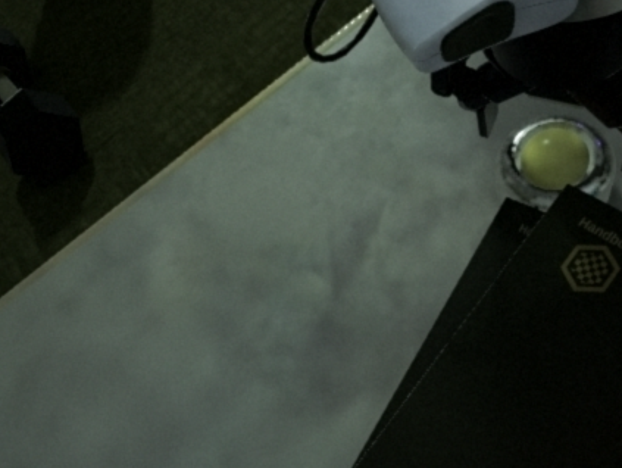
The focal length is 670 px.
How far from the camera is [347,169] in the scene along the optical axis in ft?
1.76

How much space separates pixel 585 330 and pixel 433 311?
0.532ft

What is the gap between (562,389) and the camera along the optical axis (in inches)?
12.18

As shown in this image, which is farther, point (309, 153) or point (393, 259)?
point (309, 153)

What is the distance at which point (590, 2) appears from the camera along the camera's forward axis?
267mm

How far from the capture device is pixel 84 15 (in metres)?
1.35

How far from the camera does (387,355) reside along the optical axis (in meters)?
0.47

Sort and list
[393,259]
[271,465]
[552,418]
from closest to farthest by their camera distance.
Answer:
[552,418] → [271,465] → [393,259]

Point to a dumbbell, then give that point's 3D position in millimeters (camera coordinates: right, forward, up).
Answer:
(24, 115), at (-476, 1102, 196)

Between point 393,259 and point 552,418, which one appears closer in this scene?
point 552,418

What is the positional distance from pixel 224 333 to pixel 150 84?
0.83 meters

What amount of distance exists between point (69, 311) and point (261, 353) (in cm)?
17.7

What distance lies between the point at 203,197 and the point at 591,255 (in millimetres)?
328

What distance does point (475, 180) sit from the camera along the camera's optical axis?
1.651 feet

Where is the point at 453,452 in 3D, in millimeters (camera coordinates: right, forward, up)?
(66, 311, -101)

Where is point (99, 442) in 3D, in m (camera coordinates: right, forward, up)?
(-0.161, 0.502, -0.158)

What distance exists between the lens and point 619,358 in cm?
30.8

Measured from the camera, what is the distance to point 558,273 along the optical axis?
0.33 m
